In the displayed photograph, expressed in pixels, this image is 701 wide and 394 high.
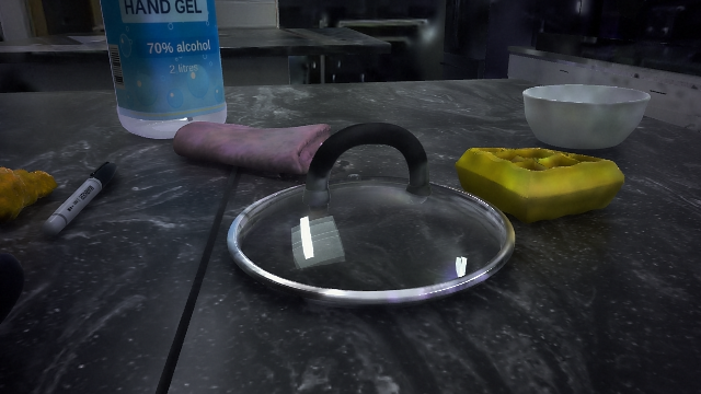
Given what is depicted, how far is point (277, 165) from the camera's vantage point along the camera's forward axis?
0.428 metres

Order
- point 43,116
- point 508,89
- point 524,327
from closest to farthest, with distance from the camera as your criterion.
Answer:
point 524,327 → point 43,116 → point 508,89

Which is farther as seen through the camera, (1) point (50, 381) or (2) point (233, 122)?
(2) point (233, 122)

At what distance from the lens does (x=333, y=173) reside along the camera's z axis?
17.38 inches

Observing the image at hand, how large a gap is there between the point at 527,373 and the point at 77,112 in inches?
28.21

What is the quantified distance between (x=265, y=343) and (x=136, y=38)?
41.2cm

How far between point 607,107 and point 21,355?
468mm

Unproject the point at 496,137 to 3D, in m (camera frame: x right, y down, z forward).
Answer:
(0.158, -0.065, 0.555)

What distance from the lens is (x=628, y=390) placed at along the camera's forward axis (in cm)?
19.0

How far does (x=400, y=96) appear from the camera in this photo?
811 mm

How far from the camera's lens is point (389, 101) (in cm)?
77.5

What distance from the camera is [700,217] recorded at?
34.2 cm

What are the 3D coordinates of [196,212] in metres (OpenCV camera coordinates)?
(-0.108, 0.011, 0.360)

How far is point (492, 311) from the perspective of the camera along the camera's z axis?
240mm

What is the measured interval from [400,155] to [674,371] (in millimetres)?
320

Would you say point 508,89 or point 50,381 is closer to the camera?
point 50,381

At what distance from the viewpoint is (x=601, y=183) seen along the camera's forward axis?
33.8 centimetres
